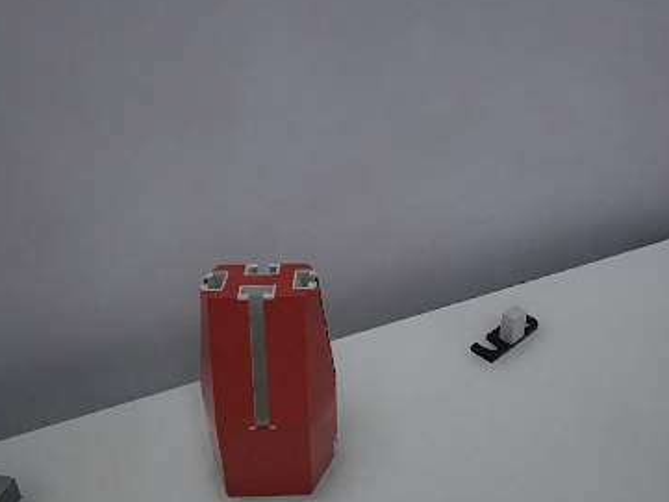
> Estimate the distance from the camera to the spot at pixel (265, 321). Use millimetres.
211mm.
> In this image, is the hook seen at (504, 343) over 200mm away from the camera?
Yes.
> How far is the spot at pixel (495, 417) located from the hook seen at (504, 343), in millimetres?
57mm.
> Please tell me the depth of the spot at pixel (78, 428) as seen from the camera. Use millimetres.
284mm.
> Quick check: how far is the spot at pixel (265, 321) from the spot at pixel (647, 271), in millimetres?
323mm.
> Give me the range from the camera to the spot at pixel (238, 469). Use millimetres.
235mm.
